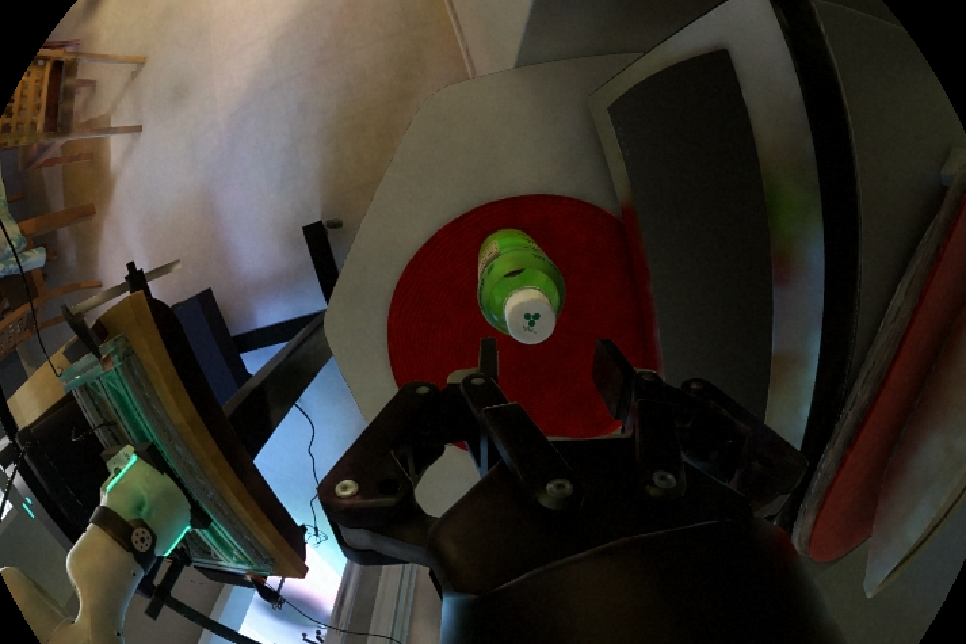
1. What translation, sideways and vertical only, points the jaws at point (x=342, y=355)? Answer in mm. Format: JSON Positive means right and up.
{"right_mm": -216, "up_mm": -128}
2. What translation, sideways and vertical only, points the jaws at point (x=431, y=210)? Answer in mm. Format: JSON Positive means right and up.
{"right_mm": -87, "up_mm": 52}
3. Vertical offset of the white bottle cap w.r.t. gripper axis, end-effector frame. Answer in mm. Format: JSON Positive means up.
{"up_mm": 3}
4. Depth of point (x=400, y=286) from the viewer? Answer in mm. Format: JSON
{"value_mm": 420}
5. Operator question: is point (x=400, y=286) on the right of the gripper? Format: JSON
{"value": false}
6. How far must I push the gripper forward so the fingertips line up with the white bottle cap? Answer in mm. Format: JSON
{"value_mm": 47}
